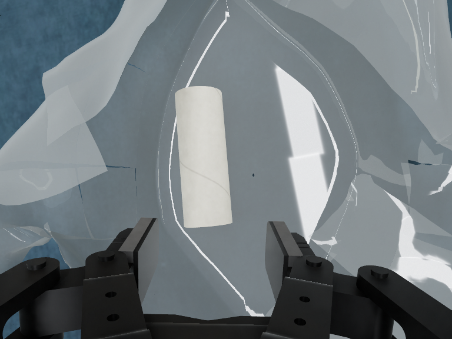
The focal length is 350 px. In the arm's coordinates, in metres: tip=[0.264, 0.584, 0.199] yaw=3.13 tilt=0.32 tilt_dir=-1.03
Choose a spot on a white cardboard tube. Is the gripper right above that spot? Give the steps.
White cardboard tube: at (193, 103)
Going straight down, the gripper lands at: (245, 220)
Offset right in the image: about -0.039 m
Offset up in the image: about 0.091 m
Image right, in the arm's axes = (cos(yaw), sin(yaw)) = (cos(3.13), sin(3.13)) = (-1.000, 0.012)
Image up, in the arm's axes = (-sin(yaw), cos(yaw)) = (-0.012, -1.000)
Move = offset right * image right + offset up * image up = -0.039 * (-1.000, 0.012) + 0.091 * (-0.012, -1.000) = (0.038, -0.091) m
New position = tip + move = (0.264, 0.584) + (0.038, -0.091) = (0.302, 0.493) m
Length of the move = sqrt(0.038^2 + (-0.091)^2) = 0.099 m
Lined up (within 0.02 m)? 0.099 >= 0.02, so no
